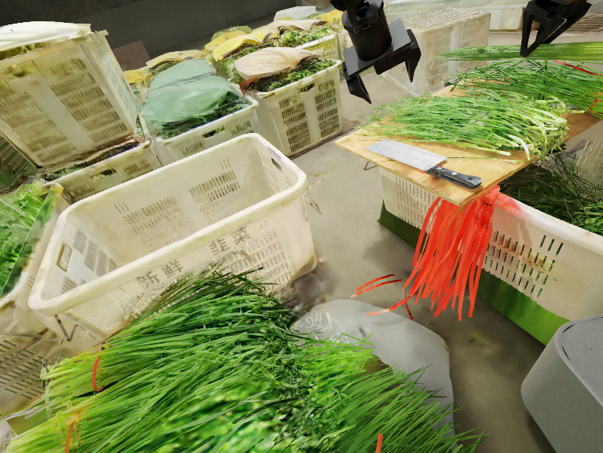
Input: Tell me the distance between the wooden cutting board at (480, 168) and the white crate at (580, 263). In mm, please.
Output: 221 mm
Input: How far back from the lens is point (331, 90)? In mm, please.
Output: 1501 mm
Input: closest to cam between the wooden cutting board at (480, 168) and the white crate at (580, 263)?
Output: The white crate
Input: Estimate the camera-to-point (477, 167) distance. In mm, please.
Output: 566 mm
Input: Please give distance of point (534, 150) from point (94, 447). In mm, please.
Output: 929 mm
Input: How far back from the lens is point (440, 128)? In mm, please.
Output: 659 mm
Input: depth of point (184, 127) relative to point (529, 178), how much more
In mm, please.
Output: 464 mm
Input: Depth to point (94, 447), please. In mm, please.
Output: 490 mm
